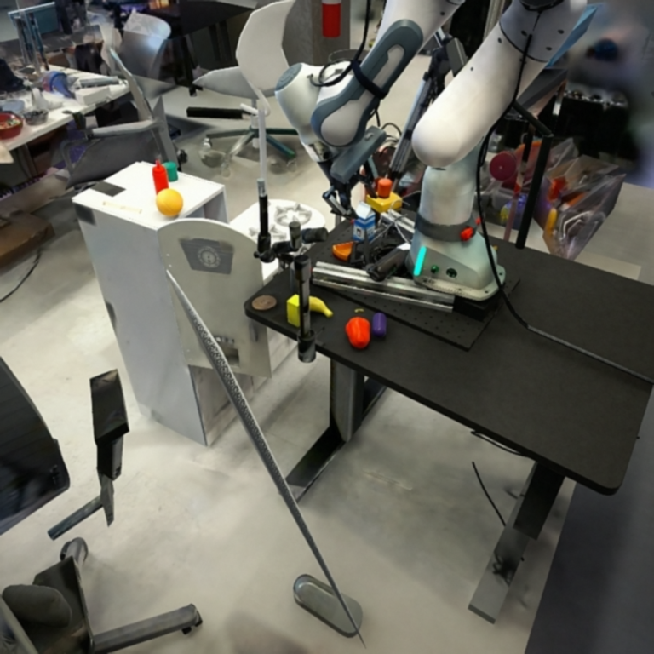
(1) How far does the orange-yellow ball at [171, 199] lie from the point of view of this shot?
Solution: About 140 centimetres.
(2) How far does point [241, 575] lie from the point of view of this shot?
Solution: About 161 centimetres.
(3) How far does the red pepper toy at [362, 339] lie from the point of view of this shot?
Solution: About 123 centimetres.
(4) How far does point [78, 512] lie from the point of view of this shot?
Solution: About 129 centimetres.
(5) How far does point [163, 169] lie from the point of view of this shot?
Solution: About 143 centimetres.
(6) How far does point [534, 527] lie from the point of view of this shot?
Solution: About 163 centimetres.
(7) Report the depth value at point [532, 461].
Solution: 189 centimetres.
